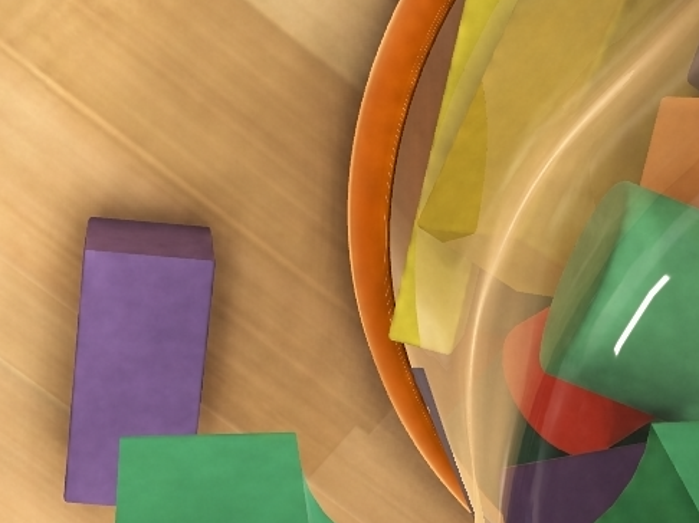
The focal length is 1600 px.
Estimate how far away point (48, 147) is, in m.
0.47
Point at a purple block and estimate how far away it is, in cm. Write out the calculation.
Pixel: (130, 272)
Edge pixels: (74, 359), (204, 370)
Size in the image = √((204 − 74)² + (370 − 359)²) = 130 px
True size ≈ 3.7 cm
Distance from the camera = focal length × true size ÷ size in the image = 1600 × 3.7 ÷ 130 = 45.5 cm
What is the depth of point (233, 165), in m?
0.47
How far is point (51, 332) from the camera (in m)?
0.48
